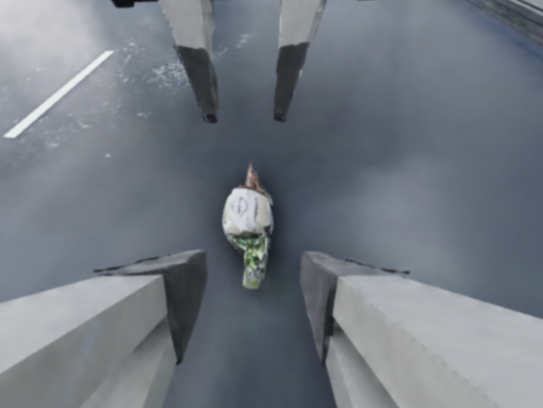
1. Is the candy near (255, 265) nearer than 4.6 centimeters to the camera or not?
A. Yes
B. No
B
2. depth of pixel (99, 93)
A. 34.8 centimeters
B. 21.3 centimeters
B
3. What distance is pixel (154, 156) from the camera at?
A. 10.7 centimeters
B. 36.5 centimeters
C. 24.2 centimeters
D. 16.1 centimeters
D
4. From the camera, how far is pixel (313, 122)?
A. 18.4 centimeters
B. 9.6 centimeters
A
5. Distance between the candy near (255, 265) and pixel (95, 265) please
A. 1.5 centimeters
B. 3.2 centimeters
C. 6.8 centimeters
C
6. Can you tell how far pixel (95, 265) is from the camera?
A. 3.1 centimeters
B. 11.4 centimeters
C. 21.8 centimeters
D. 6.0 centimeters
B
